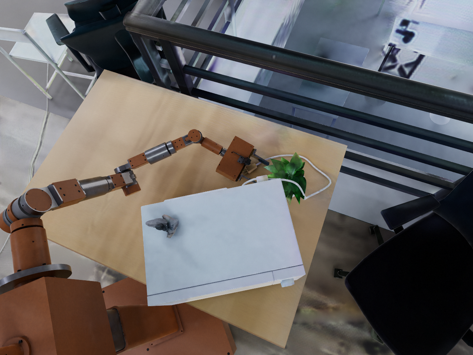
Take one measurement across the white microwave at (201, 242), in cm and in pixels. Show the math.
Real size ≈ 46.0 cm
Endpoints: (144, 252), (293, 228)
Size in pixels = √((293 - 144)² + (252 - 228)²) = 151 px
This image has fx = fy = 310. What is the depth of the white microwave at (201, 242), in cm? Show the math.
Distance from the camera = focal length × real size / size in pixels = 310 × 46.0 / 151 = 94.4 cm
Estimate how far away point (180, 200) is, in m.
1.00
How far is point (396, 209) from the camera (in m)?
1.29
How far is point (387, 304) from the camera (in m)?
1.36
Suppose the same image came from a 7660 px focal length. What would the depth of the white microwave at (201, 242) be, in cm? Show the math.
Distance from the camera = focal length × real size / size in pixels = 7660 × 46.0 / 151 = 2333.5 cm
